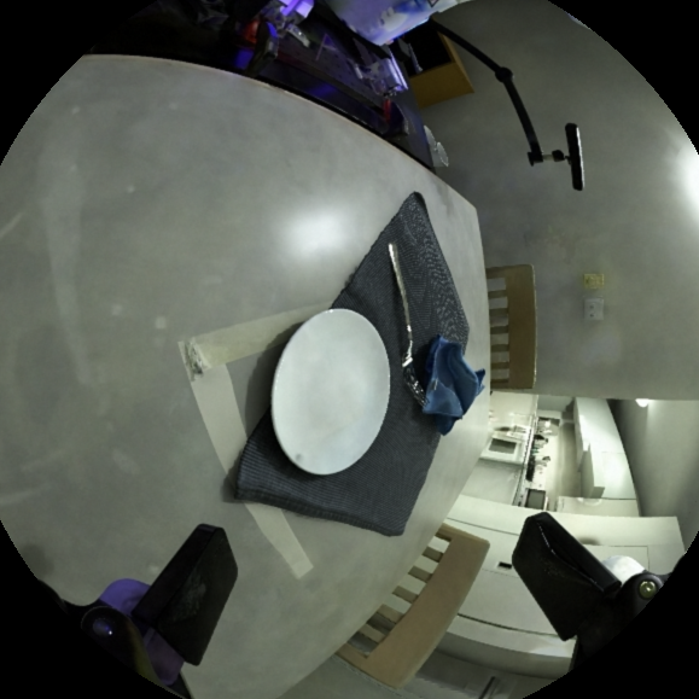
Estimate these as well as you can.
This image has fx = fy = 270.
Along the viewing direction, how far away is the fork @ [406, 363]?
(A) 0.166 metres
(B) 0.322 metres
(B)
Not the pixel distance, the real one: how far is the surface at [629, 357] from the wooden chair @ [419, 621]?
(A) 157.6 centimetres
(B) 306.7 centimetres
(A)
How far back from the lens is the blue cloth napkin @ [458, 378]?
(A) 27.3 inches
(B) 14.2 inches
(B)
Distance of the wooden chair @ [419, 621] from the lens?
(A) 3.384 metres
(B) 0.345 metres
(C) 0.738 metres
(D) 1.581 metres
(B)
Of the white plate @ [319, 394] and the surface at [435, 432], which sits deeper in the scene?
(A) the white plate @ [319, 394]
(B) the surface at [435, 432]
(B)
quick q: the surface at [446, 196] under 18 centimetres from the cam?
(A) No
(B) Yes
(A)
